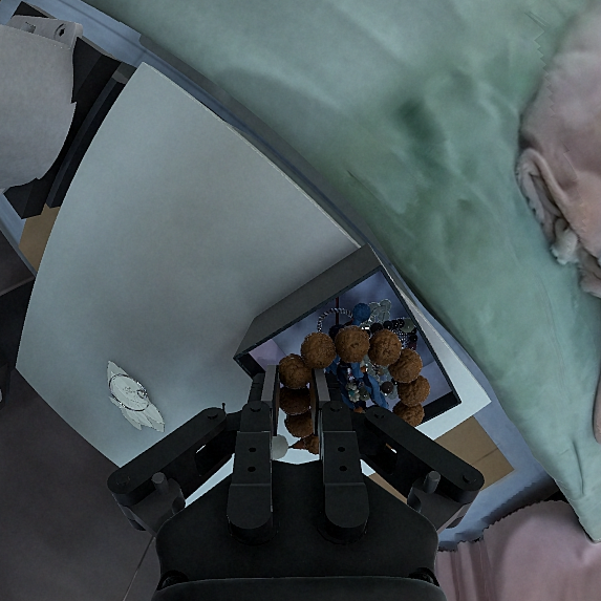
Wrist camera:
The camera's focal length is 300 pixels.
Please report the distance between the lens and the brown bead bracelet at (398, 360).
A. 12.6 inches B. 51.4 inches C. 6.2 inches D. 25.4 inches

C.

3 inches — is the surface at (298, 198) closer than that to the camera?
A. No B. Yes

A.

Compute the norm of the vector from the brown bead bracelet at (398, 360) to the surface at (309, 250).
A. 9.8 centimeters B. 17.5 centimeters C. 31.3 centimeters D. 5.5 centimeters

A.

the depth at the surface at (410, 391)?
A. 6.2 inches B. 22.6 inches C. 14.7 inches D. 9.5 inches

A.

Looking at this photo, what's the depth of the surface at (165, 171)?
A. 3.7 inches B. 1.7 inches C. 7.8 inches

C.

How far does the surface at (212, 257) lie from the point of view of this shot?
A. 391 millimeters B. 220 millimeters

B.

